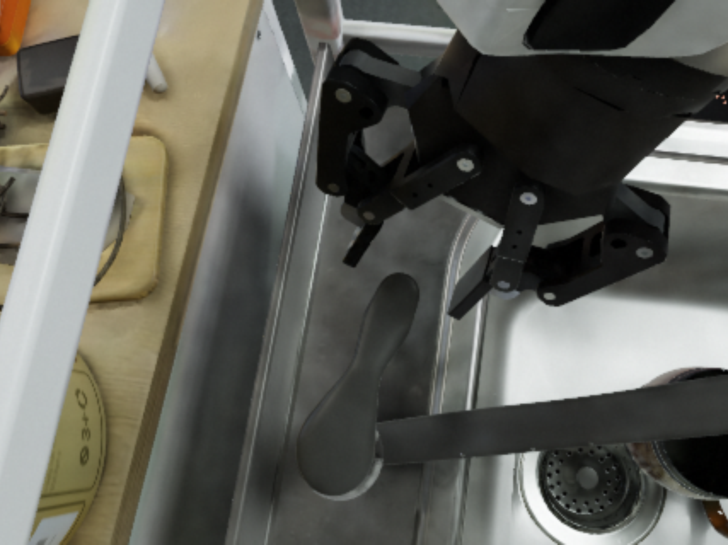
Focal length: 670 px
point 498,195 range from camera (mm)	246
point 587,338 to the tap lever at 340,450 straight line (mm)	327
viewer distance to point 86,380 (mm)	431
